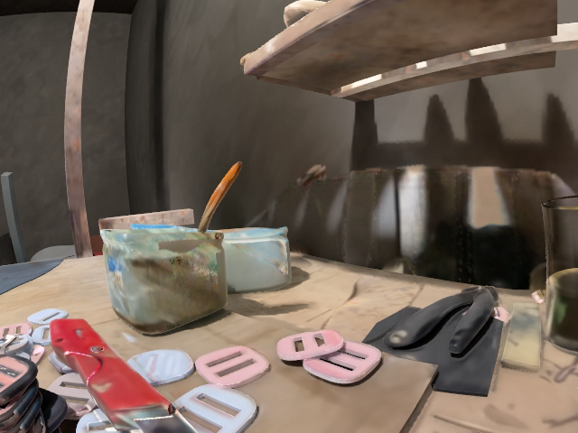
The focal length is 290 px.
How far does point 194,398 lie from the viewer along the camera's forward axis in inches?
4.83

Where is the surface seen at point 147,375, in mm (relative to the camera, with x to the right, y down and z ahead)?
(-85, 96, 139)

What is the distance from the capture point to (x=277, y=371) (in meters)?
0.15

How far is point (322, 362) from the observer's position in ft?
0.50

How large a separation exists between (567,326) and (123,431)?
267mm

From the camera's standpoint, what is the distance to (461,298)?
0.23 meters

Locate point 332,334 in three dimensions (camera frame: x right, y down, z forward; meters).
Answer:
(0.030, 0.081, 0.183)

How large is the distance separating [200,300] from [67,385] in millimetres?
136

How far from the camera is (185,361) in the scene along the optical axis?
6.30 inches

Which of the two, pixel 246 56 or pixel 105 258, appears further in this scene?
pixel 246 56

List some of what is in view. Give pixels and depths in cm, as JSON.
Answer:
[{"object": "pink buckle", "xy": [308, 342], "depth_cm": 17.7}, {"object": "tub", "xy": [180, 291], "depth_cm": 21.7}, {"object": "red utility knife", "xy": [138, 397], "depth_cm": 10.1}]

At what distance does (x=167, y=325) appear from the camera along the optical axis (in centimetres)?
20.6

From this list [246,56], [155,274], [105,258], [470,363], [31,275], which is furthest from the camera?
[31,275]

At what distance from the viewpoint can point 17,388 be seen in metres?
0.07

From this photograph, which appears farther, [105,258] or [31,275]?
[31,275]

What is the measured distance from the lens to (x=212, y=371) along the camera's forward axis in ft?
0.49

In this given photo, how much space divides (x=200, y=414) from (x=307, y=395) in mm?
56

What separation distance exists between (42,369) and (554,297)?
1.170 ft
